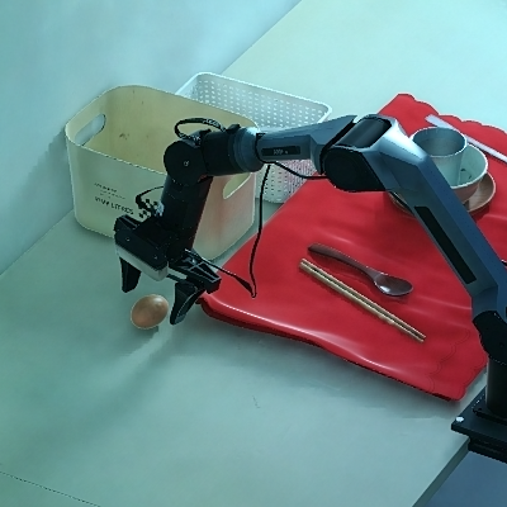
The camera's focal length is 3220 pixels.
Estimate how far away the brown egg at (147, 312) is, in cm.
426.6
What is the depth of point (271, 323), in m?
4.142
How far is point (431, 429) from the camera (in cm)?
401.7
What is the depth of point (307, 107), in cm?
449.4
